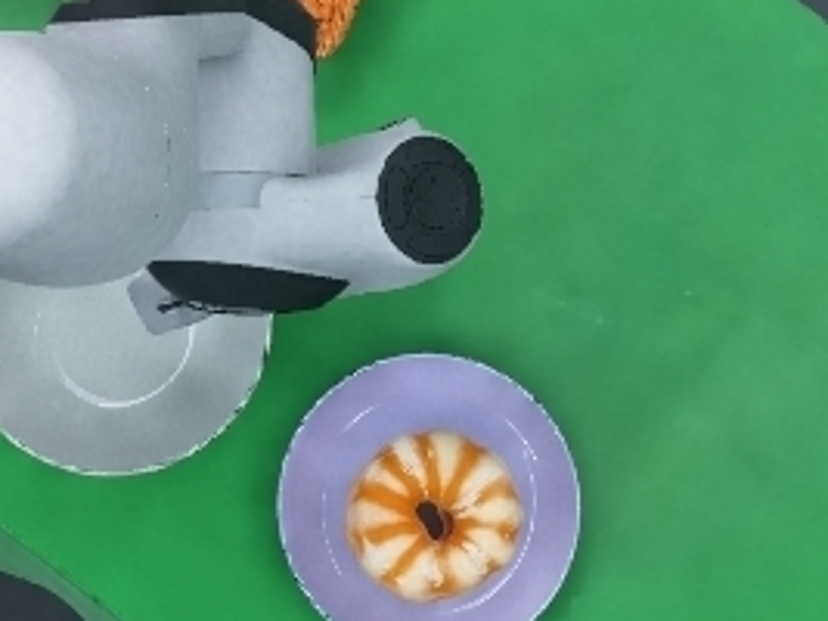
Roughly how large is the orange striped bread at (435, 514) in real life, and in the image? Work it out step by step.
True size ≈ 11.2 cm
Edges: (347, 528), (520, 501)
Apparent size = √((520 − 347)² + (528 − 501)²) = 175 px
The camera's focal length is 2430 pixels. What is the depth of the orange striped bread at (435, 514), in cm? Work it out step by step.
Depth = focal length × true size / apparent size = 2430 × 11.2 / 175 = 155.5 cm
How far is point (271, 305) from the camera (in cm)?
130.2
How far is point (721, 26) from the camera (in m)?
1.734
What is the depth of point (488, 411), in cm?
164.6
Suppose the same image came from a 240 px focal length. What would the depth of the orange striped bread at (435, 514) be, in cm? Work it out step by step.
Depth = focal length × true size / apparent size = 240 × 11.2 / 175 = 15.4 cm
